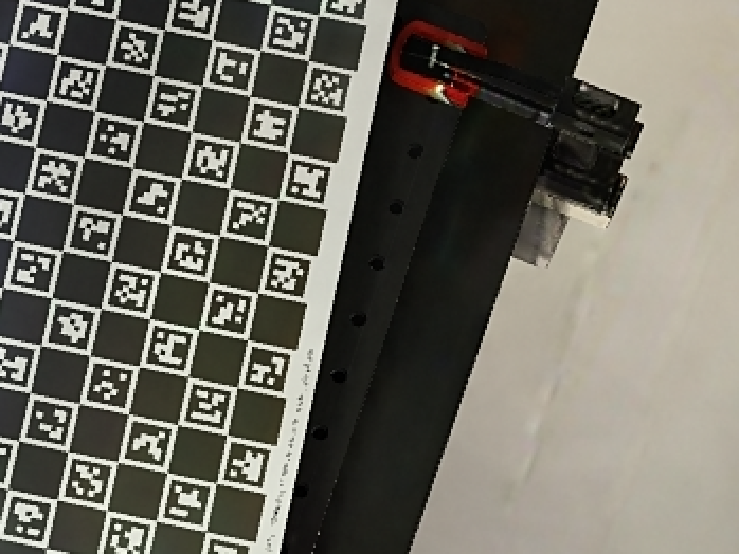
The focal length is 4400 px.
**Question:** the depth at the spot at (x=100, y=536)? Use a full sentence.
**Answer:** The distance between the lens and the spot at (x=100, y=536) is 173 cm.

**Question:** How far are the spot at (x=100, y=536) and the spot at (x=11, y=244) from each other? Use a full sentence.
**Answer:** The spot at (x=100, y=536) and the spot at (x=11, y=244) are 12 cm apart.

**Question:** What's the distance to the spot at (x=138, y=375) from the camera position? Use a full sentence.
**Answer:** The range from the camera to the spot at (x=138, y=375) is 175 cm.

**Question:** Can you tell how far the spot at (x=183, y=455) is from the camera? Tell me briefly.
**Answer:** The spot at (x=183, y=455) is at a depth of 174 cm.

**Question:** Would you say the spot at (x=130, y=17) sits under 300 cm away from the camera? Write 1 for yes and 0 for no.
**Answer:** 1

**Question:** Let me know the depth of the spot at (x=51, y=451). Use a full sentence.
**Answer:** The range from the camera to the spot at (x=51, y=451) is 174 cm.

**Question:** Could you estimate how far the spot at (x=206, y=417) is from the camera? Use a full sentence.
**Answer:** From the look of it, the spot at (x=206, y=417) is 175 cm from the camera.

